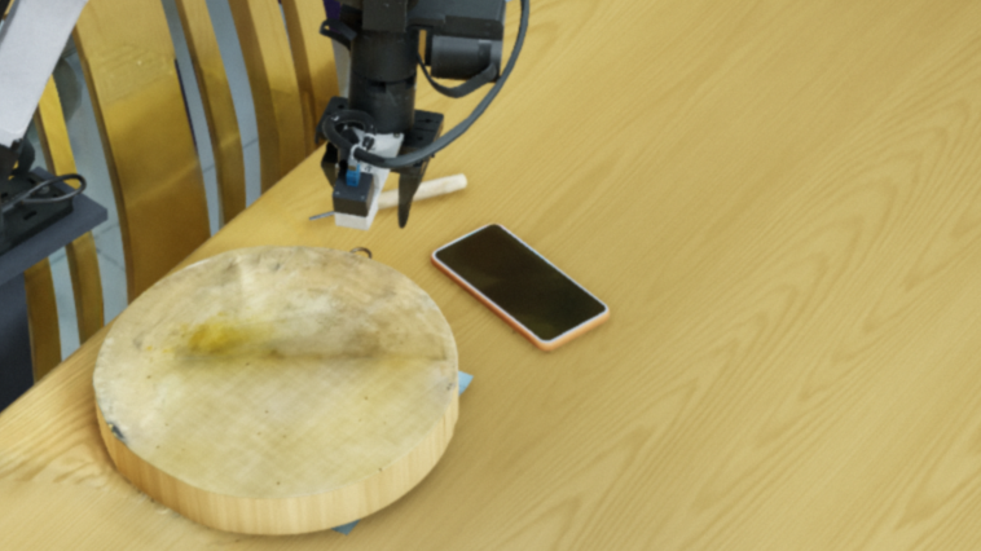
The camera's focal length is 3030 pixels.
depth from camera for the round wooden cutting board
Answer in m.
Answer: ~2.53 m.
Check whether the round wooden cutting board measures more than 0.7 m from side to side.
Answer: Nope.
Quick one: depth of the phone? Answer in m.
Answer: ~2.66 m.
